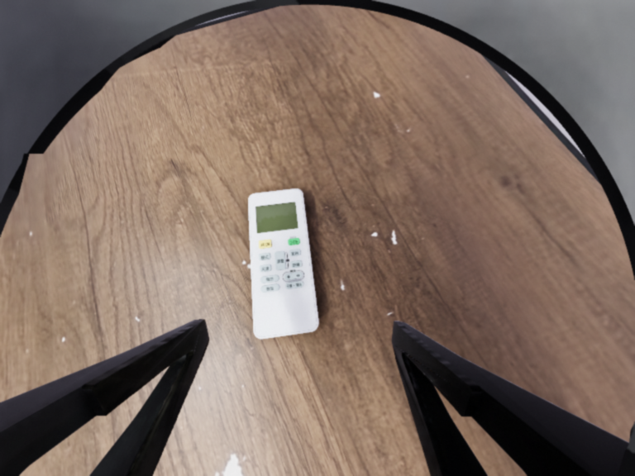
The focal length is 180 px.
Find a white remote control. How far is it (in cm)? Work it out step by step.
Position in the image: (276, 271)
Endpoints: (270, 191), (287, 335)
Size in pixels = √((287 - 270)² + (335 - 191)²) = 145 px
Physical size ≈ 12.8 cm
Depth = focal length × physical size / size in pixels = 180 × 12.8 / 145 = 15.9 cm
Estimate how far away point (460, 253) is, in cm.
18.4
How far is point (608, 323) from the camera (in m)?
0.169
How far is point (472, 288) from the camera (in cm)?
17.5
